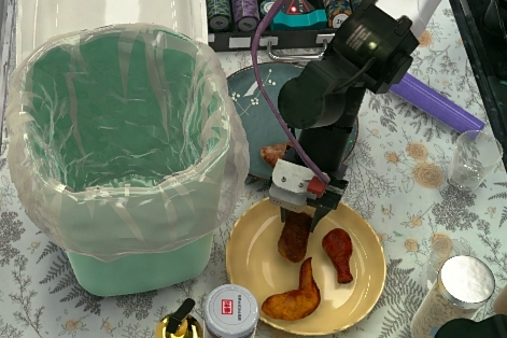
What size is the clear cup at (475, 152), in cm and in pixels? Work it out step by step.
Actual size ≈ 8.2 cm
Endpoints: (450, 182), (491, 135)
Size in pixels = √((491 - 450)² + (182 - 135)²) = 62 px
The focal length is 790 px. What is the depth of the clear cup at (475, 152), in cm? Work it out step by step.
Distance = focal length · actual size / size in pixels = 790 · 8.2 / 62 = 104.5 cm
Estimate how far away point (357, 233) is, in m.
1.032
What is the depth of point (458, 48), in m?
1.230
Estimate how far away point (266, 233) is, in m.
1.039
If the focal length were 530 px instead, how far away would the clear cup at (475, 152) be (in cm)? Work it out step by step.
Distance = focal length · actual size / size in pixels = 530 · 8.2 / 62 = 70.1 cm
